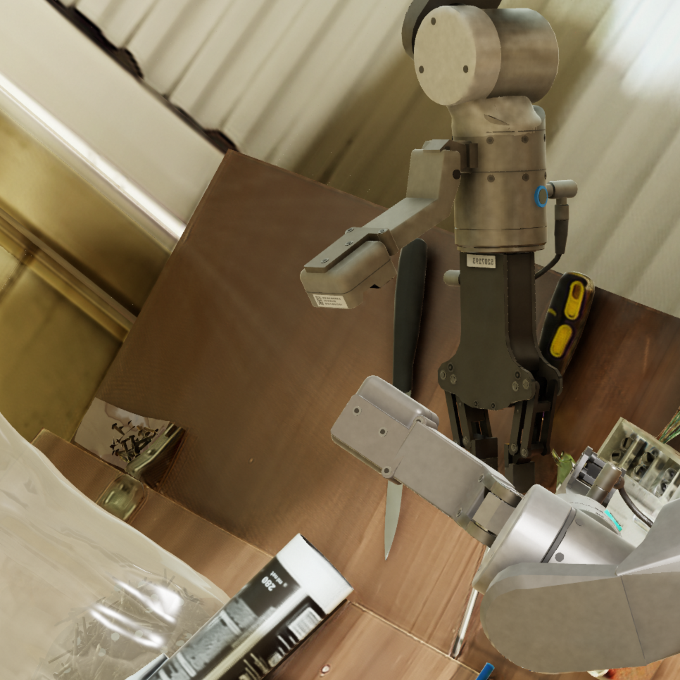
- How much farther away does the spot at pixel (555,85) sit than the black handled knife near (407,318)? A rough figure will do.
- About 54 centimeters.
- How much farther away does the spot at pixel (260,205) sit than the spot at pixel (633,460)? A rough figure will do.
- About 45 centimeters.
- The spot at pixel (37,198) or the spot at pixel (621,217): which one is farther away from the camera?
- It's the spot at pixel (621,217).
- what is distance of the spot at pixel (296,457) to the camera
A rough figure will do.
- 211 centimeters or so.
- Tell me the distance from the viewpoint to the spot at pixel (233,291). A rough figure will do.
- Somewhere near 224 centimeters.
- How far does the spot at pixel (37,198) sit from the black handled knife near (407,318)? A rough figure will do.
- About 37 centimeters apart.
